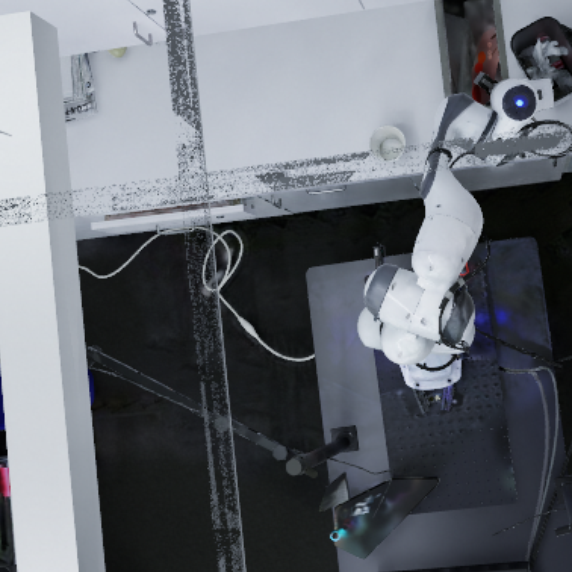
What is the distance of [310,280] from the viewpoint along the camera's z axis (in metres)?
2.956

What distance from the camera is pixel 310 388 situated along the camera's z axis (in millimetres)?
3754

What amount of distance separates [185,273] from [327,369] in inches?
41.25

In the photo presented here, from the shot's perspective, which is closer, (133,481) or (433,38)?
(433,38)

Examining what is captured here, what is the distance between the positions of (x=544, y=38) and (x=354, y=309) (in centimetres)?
82.5

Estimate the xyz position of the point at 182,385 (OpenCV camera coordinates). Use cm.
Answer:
(-34.6, 33.1, 384.2)

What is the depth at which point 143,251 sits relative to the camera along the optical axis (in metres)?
3.883

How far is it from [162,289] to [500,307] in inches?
54.69

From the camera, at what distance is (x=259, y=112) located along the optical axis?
294.0 cm

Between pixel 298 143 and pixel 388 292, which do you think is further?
pixel 298 143

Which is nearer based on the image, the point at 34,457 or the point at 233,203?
the point at 34,457

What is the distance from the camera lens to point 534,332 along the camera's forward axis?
2837mm

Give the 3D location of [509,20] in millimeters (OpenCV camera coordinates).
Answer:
(558, -664, 2818)

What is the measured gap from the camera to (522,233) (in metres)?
3.631

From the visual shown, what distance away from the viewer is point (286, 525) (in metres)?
3.757

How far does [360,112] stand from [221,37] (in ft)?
1.387

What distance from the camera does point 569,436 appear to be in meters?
3.584

